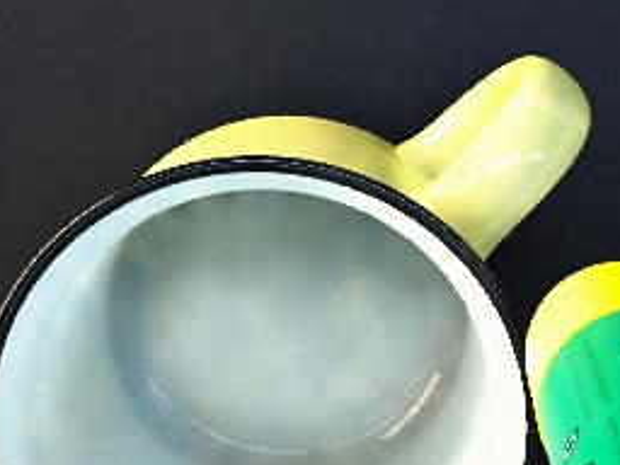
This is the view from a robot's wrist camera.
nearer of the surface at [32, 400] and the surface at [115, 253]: The surface at [32, 400].
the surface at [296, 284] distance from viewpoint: 14 inches.
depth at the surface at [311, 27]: 13 inches.
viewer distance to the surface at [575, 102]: 11 inches.
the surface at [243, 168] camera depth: 10 inches.
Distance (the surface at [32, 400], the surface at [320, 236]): 3 inches.
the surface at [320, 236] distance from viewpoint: 14 inches.
